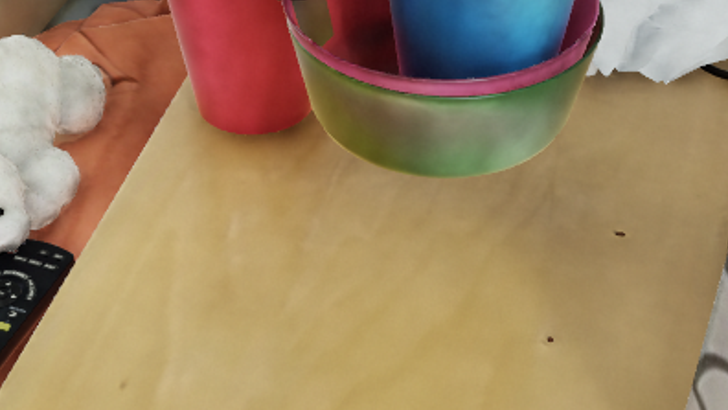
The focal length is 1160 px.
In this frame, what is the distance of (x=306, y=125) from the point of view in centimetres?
55.5

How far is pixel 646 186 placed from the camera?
0.52m

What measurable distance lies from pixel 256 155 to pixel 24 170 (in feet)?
1.03

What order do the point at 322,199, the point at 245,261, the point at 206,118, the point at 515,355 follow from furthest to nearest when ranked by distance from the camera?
the point at 206,118
the point at 322,199
the point at 245,261
the point at 515,355

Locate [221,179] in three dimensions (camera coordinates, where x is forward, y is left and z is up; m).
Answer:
(0.523, 0.064, 0.012)

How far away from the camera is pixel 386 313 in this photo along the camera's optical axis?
0.46m

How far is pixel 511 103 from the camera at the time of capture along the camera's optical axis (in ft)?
1.31

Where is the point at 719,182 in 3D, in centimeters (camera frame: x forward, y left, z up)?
(51.8, -16.0, 1.0)

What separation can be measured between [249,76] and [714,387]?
264mm

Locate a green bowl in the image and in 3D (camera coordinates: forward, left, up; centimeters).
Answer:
[383,124], at (41.1, -0.7, 2.9)

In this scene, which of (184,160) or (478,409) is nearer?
(478,409)

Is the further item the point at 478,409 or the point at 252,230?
the point at 252,230

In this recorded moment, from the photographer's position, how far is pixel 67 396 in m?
0.42

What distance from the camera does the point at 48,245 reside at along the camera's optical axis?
2.555 feet

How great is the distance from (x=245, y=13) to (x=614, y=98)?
19.2 centimetres

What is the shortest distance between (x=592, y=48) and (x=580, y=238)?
0.10 meters

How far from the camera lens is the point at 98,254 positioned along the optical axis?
48.4 cm

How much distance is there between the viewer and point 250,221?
19.67 inches
